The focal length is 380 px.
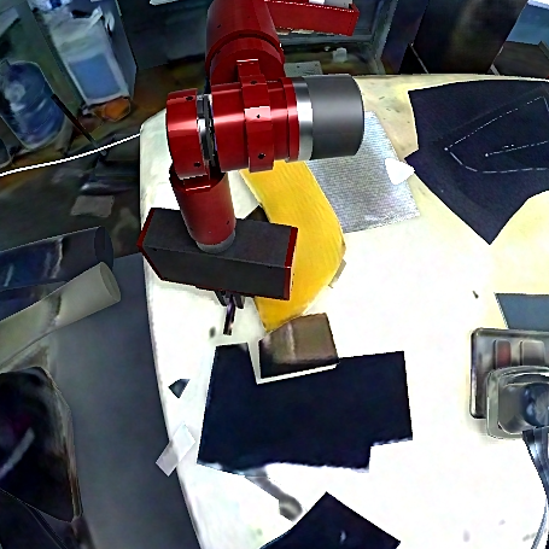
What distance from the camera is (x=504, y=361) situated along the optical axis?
439 millimetres

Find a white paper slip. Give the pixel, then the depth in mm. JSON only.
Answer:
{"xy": [171, 450], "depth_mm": 434}

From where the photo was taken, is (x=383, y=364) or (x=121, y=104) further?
(x=121, y=104)

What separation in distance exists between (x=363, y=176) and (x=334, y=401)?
0.33 meters

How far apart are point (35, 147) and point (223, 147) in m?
1.90

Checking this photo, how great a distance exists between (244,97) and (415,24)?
1711mm

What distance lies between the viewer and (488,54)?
0.63 metres

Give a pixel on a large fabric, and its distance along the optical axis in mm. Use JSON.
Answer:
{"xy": [492, 135], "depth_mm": 572}

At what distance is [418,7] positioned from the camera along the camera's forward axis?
131.7 cm

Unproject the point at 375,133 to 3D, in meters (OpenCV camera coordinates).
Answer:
(0.160, -0.232, 0.572)

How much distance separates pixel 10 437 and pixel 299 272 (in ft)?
2.67

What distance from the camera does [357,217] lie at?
0.52 m

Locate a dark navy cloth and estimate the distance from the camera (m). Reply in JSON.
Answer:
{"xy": [297, 431], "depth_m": 0.433}

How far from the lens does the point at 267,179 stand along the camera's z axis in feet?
1.77

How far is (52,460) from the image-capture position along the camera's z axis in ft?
2.43

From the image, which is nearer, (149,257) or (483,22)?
(149,257)

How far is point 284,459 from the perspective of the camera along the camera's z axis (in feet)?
1.39

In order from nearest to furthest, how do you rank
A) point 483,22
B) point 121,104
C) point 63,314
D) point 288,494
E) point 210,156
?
1. point 210,156
2. point 288,494
3. point 483,22
4. point 63,314
5. point 121,104

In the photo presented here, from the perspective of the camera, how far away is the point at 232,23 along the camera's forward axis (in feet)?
0.83

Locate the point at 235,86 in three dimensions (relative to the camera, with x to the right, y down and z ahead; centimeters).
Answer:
(-2.7, -11.2, 20.8)
